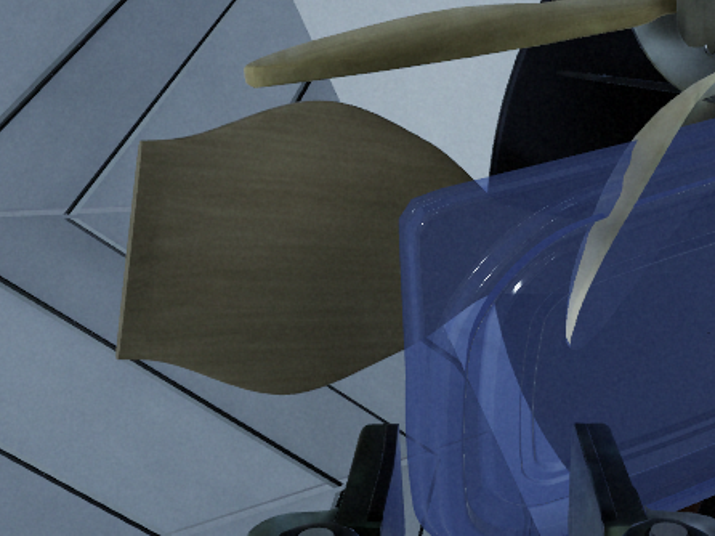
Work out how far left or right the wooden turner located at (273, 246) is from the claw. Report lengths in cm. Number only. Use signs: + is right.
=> -4.5
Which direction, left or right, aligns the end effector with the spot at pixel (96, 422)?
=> left
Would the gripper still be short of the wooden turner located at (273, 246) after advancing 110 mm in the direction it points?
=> no
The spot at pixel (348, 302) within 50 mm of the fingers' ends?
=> no
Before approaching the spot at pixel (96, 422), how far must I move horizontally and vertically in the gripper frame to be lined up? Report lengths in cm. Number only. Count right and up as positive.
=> (-14.8, -7.3)
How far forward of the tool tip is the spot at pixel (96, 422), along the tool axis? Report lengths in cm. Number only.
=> 20.1
